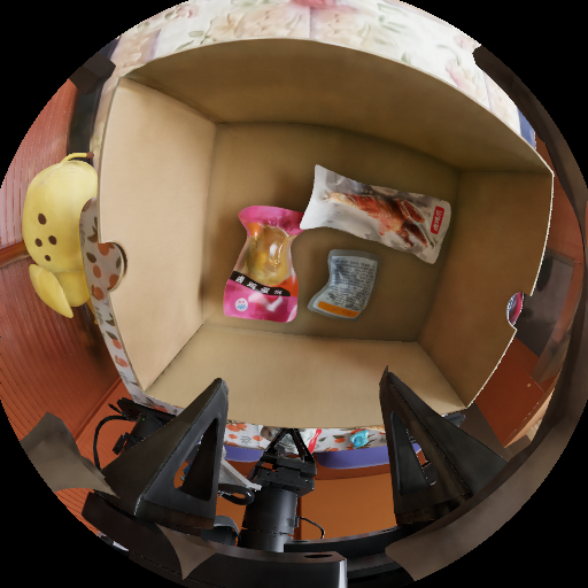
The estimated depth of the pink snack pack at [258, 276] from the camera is 197 mm.
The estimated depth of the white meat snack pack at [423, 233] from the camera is 191 mm.
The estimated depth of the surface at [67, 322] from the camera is 443 mm.
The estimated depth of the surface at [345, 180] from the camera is 166 mm.
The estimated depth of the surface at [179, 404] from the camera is 145 mm.
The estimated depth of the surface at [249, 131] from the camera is 167 mm.
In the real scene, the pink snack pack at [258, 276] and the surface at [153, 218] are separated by 106 mm, point to point.
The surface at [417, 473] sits 61 mm from the camera.
